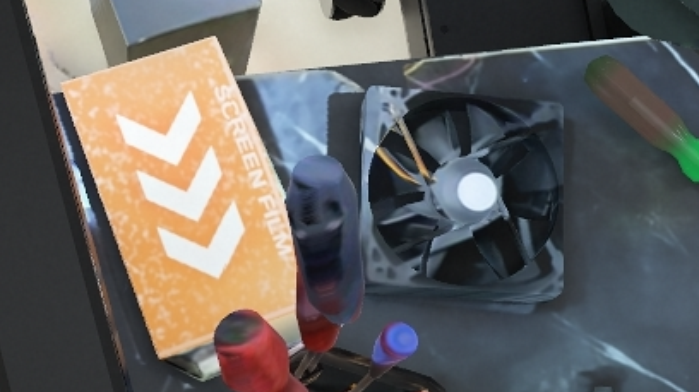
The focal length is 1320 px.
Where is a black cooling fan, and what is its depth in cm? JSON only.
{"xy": [477, 207], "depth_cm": 80.1}
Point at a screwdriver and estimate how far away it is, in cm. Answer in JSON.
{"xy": [605, 77], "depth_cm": 83.7}
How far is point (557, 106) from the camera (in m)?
0.82
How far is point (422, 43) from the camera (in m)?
1.53
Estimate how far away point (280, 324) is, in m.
0.78
